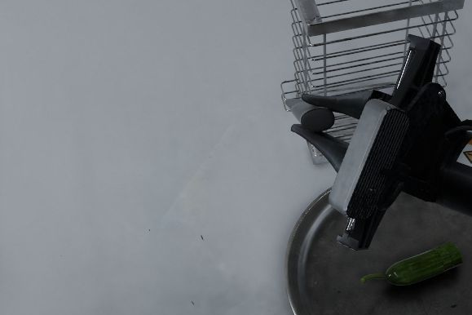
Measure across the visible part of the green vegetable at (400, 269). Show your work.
True span ≈ 2.4 cm
Opposite edges: (398, 262), (406, 284)
Apparent span = √((406 − 398)² + (284 − 262)²) = 23 px
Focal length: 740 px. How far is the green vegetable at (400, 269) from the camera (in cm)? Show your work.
Depth = focal length × true span ÷ apparent span = 740 × 2.4 ÷ 23 = 77.2 cm
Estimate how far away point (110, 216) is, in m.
0.78
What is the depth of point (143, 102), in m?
0.89
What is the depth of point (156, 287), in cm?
73.5
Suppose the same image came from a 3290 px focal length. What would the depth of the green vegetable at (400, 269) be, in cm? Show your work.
Depth = focal length × true span ÷ apparent span = 3290 × 2.4 ÷ 23 = 343.3 cm
